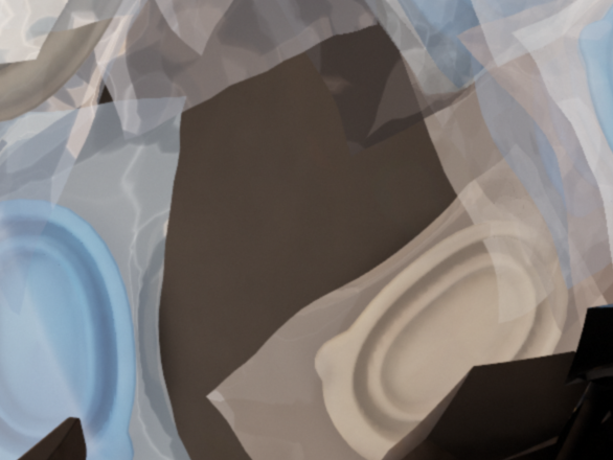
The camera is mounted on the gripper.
**Question:** Estimate how far from the lens the bagged beige container at (520, 294) is. Answer in millimeters. Reply in plain English.
**Answer:** It's about 244 mm away.

**Question:** Estimate how far from the lens the spot at pixel (494, 390) is. Answer in millimeters. Reply in plain English.
**Answer:** It's about 21 mm away.

**Question:** Estimate how far from the lens the spot at pixel (289, 81) is. Answer in millimeters. Reply in plain English.
**Answer:** It's about 236 mm away.

**Question:** Estimate how far from the lens the spot at pixel (298, 281) is. Answer in millimeters. Reply in plain English.
**Answer:** It's about 241 mm away.

**Question:** Estimate how far from the lens the spot at pixel (256, 200) is. Answer in millimeters. Reply in plain English.
**Answer:** It's about 236 mm away.

